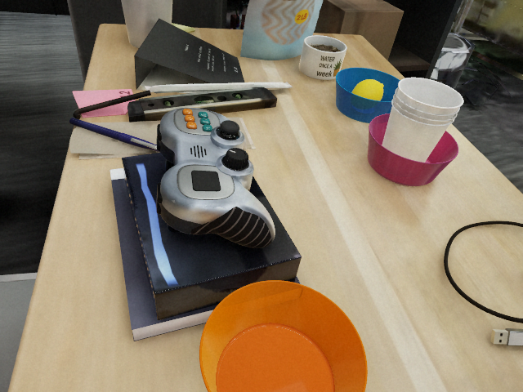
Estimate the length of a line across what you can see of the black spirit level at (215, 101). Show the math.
True size ≈ 22.6 cm
Endpoints: (128, 112), (275, 95)
Size in the image = √((275 - 128)² + (112 - 95)²) = 148 px
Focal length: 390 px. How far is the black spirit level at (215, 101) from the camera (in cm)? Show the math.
Depth = focal length × true size / size in the image = 390 × 22.6 / 148 = 59.6 cm
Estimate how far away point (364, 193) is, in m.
0.501
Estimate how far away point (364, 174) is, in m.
0.531
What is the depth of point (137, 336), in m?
0.320
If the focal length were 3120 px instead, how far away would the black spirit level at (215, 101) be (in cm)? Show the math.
Depth = focal length × true size / size in the image = 3120 × 22.6 / 148 = 476.4 cm
